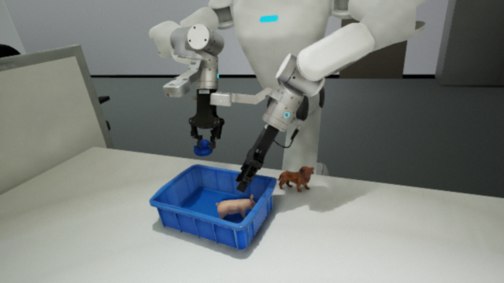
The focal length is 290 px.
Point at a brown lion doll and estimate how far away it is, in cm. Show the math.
Location: (305, 173)
Opposite edges: (294, 172), (299, 192)
Size in the image = √((299 - 294)² + (192 - 172)²) = 21 px
Physical size ≈ 5.5 cm
Distance from the camera = focal length · physical size / size in the image = 290 · 5.5 / 21 = 76.0 cm
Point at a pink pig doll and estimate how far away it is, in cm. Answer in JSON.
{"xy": [246, 205], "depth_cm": 63.7}
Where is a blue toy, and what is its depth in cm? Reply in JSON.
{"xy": [202, 148], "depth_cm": 73.6}
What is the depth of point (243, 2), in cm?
99.0
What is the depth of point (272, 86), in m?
1.063
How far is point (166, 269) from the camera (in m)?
0.550
